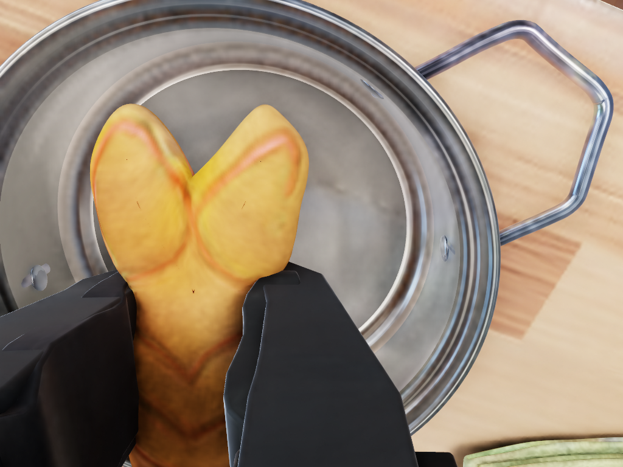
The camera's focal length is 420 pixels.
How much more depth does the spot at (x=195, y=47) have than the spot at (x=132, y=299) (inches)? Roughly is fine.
1 inch

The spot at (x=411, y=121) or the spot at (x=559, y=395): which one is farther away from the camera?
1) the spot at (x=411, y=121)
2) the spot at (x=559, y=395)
2

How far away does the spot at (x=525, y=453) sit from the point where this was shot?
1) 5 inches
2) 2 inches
1

